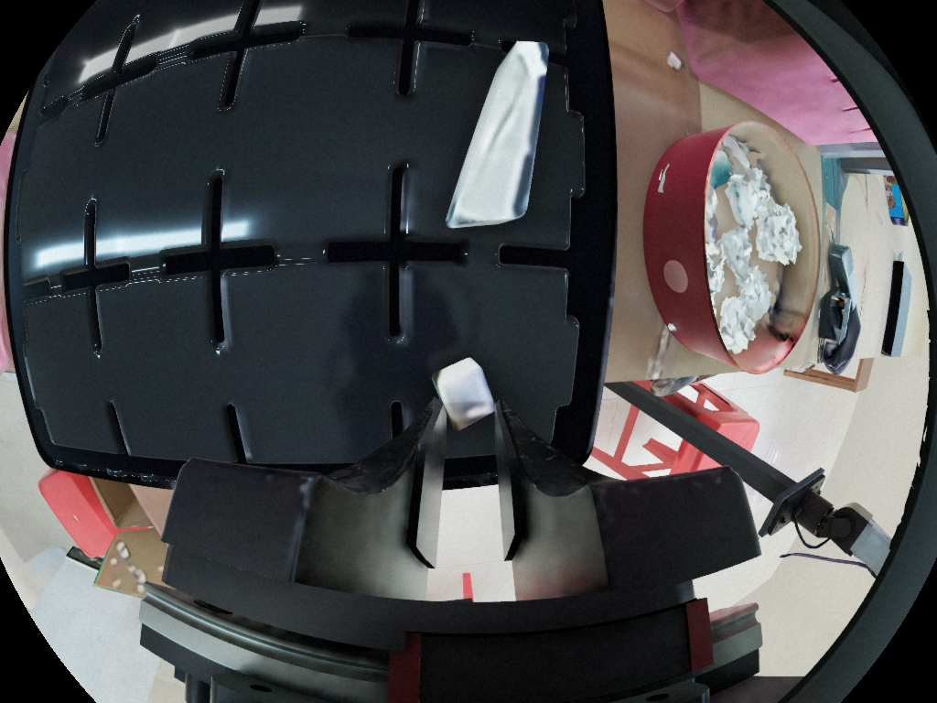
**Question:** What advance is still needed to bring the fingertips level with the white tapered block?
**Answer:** About 5.4 cm.

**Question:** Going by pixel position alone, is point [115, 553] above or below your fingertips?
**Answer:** Below.

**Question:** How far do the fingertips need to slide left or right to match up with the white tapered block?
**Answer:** 1.2 cm right.

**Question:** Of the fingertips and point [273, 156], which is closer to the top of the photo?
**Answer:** Point [273, 156].

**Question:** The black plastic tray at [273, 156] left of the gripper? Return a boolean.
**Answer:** True

